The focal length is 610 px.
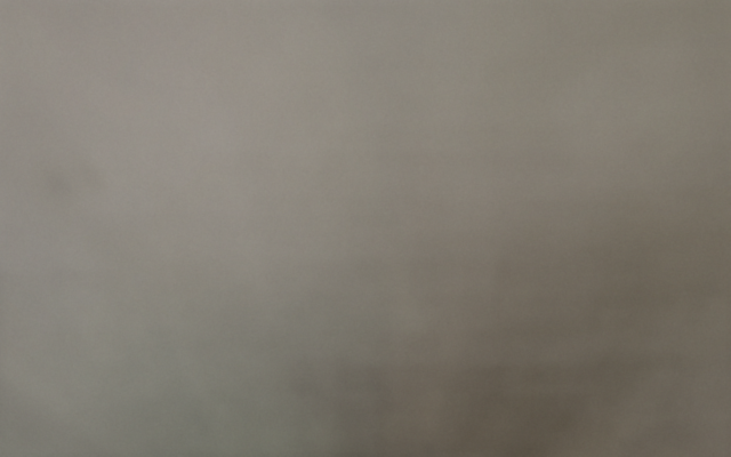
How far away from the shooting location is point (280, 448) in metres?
0.128

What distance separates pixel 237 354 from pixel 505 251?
0.052 meters

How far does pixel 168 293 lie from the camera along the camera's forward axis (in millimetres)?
105

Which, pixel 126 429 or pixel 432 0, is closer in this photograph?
pixel 432 0

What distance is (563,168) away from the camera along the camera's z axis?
94 millimetres

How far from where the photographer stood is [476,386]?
120 mm

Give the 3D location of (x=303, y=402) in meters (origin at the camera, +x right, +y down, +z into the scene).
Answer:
(-0.012, 0.035, 0.121)

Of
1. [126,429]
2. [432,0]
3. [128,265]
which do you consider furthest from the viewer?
[126,429]

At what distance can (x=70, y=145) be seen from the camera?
90 mm

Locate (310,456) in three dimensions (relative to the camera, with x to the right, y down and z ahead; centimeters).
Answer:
(-1.2, 4.9, 13.0)

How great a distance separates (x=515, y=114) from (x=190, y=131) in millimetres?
48

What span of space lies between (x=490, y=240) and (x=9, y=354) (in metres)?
0.089

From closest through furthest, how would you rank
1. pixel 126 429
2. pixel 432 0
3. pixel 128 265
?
pixel 432 0
pixel 128 265
pixel 126 429

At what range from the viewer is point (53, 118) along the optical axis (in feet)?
0.287

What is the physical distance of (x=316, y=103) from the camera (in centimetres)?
8.7

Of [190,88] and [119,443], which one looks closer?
[190,88]

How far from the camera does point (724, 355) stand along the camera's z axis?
117 mm

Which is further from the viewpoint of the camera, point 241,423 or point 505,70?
point 241,423

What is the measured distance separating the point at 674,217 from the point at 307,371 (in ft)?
0.230

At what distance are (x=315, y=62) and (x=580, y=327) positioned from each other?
0.068 metres

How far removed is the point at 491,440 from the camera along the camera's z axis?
0.129 metres

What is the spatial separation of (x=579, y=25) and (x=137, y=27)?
0.195ft

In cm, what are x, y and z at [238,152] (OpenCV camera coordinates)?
(-1.9, -1.1, 9.1)
